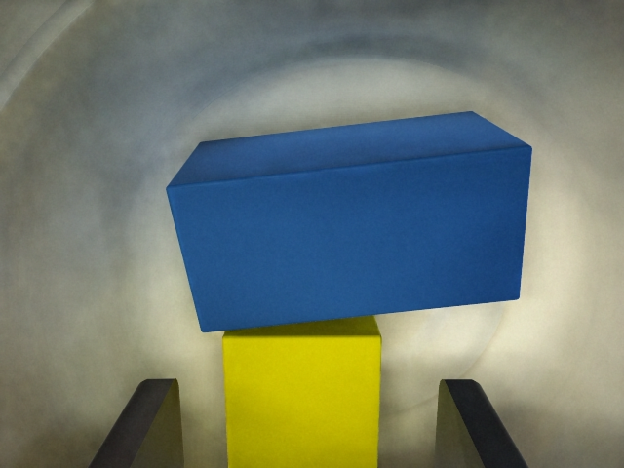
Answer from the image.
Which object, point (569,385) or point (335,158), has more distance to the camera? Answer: point (569,385)
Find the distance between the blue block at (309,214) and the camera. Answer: about 81 mm
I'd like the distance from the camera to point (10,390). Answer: about 89 mm
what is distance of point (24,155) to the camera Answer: about 80 mm
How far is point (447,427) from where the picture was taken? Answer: about 82 mm
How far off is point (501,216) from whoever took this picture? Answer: about 82 mm
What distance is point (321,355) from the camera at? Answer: about 90 mm
